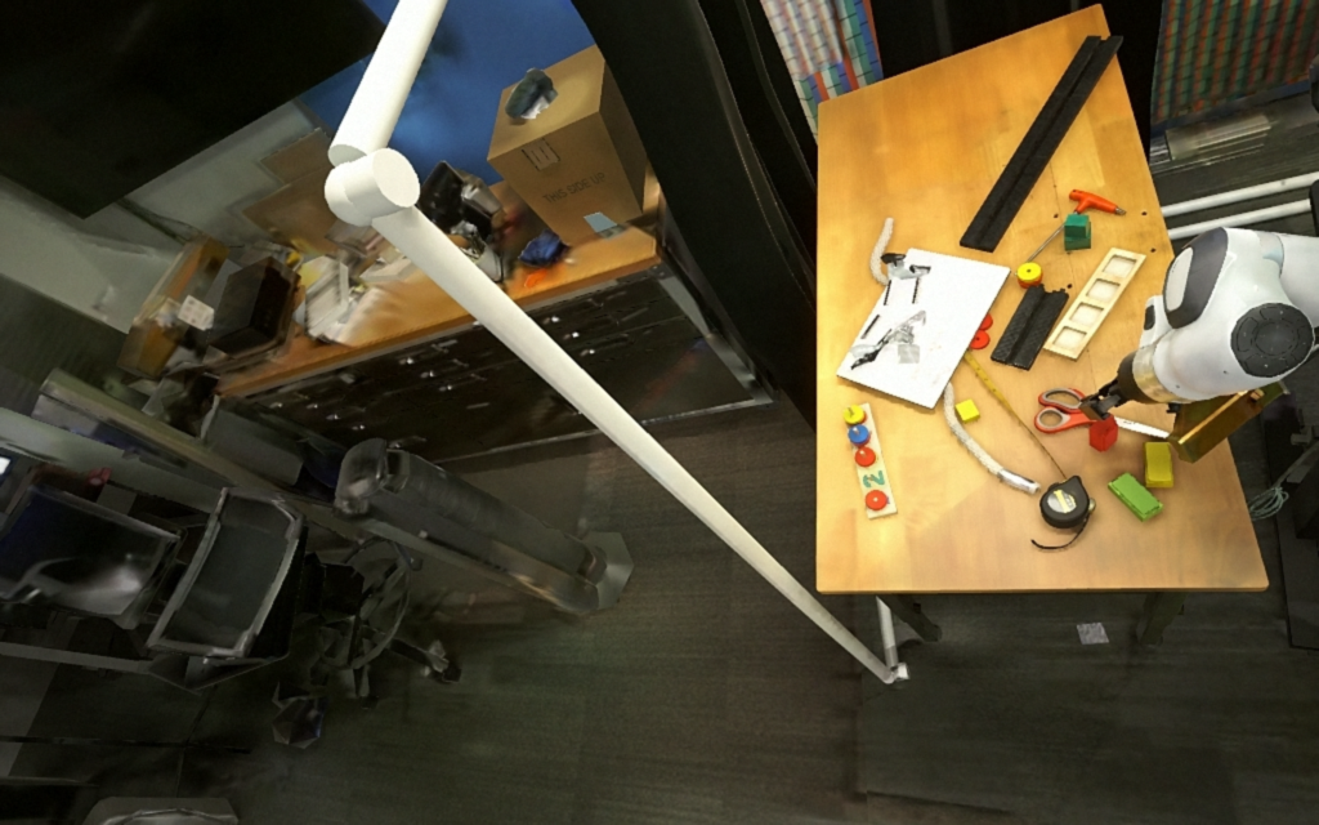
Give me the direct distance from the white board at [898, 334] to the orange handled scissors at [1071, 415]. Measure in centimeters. 31.4
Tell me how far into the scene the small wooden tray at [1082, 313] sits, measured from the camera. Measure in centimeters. 113.7
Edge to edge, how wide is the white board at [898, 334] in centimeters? 19.6
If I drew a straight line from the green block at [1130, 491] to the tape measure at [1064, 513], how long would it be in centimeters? 9.1
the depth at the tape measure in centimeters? 99.4
